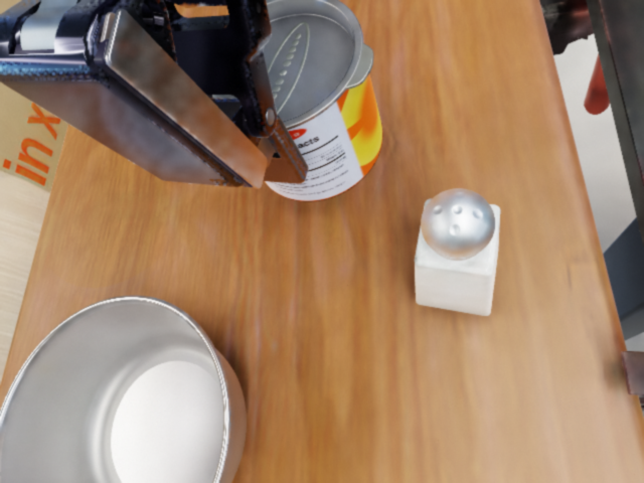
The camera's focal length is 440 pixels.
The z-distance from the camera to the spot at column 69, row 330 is 21.9 centimetres.
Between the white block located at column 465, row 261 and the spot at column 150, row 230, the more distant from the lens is the spot at column 150, row 230.
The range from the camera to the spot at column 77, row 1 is 7.9 centimetres.
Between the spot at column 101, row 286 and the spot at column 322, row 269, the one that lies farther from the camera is the spot at column 101, row 286.
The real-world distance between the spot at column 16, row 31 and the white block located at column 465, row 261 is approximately 14.7 centimetres.
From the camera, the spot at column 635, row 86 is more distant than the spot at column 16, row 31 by 16.1 centimetres.
